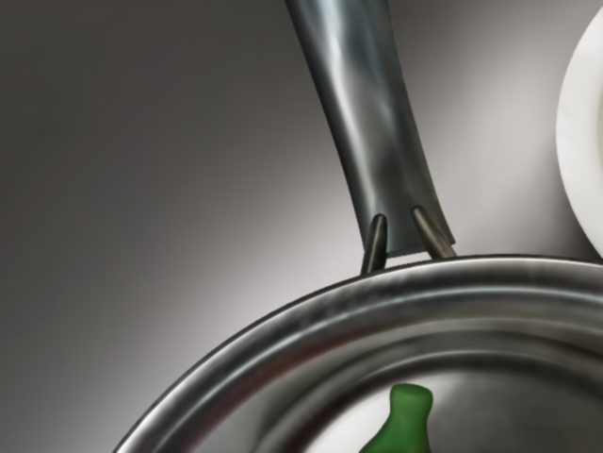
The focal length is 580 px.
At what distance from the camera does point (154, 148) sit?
0.721 ft

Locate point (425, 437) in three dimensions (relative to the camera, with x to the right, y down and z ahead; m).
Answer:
(0.028, 0.048, 0.131)

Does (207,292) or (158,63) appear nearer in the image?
(207,292)

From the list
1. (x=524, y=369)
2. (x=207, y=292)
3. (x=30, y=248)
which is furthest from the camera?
(x=30, y=248)

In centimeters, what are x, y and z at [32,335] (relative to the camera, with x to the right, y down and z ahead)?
(-10.0, 4.1, 21.6)

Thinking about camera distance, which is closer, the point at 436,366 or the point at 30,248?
the point at 436,366

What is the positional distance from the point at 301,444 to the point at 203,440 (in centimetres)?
7.2

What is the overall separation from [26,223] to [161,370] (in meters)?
0.08

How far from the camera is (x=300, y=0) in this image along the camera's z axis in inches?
4.66

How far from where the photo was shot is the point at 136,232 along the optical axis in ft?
0.70

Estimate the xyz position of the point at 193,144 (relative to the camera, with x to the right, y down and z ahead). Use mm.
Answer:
(-40, -30, 216)

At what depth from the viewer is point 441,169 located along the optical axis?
0.629ft

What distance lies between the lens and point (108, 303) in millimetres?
211

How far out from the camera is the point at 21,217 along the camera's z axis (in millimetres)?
228

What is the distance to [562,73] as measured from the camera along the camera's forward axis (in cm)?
18.9

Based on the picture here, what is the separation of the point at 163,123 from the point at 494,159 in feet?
0.40

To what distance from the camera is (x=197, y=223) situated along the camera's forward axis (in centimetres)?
20.9

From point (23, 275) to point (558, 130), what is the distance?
19.2cm

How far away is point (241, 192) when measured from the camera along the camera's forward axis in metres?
0.21

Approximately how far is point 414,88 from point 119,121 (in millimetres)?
113

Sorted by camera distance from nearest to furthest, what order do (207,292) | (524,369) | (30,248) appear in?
(524,369) < (207,292) < (30,248)

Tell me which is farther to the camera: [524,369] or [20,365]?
[20,365]

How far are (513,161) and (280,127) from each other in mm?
80
